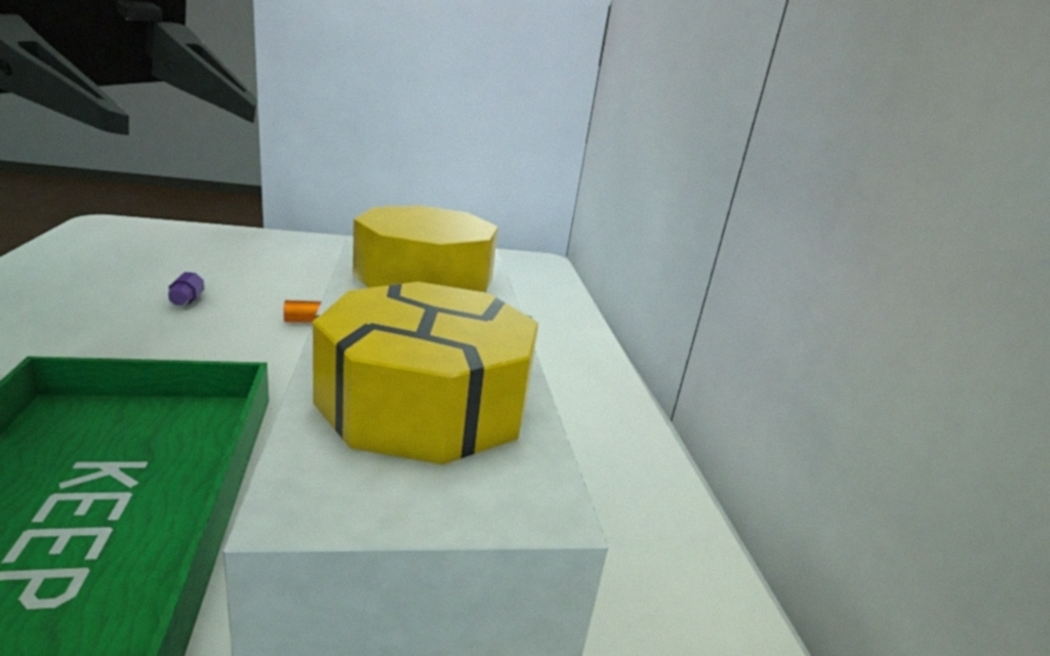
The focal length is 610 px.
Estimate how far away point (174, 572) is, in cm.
29.3
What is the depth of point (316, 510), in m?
0.087
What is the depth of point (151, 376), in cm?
41.0
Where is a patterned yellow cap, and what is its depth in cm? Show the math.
Pixel: (407, 346)
Edges: (312, 354), (528, 389)
Size in pixels = sqrt((528 - 312)**2 + (389 - 354)**2) = 219 px
Actual size ~ 3.7 cm
Depth = focal length * actual size / size in pixels = 610 * 3.7 / 219 = 10.3 cm
